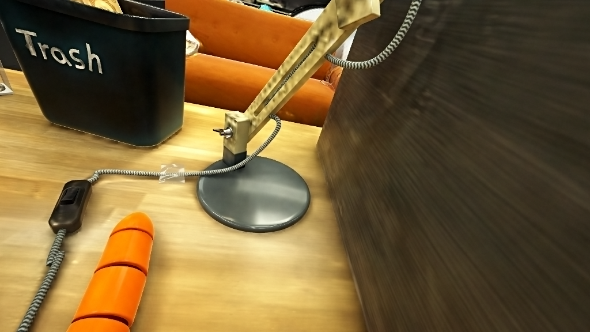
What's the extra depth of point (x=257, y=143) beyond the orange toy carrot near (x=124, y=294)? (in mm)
Point (x=257, y=143) sits 269 millimeters further back.

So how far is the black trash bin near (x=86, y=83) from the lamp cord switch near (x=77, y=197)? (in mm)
150 millimeters or so.

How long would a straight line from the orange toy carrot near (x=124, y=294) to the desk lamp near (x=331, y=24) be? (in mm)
I'd say 252 millimeters.

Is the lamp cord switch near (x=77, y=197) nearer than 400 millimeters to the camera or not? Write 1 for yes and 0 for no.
1

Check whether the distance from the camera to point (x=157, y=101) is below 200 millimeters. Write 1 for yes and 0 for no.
0

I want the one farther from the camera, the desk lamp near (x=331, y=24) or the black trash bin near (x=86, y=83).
The black trash bin is further.

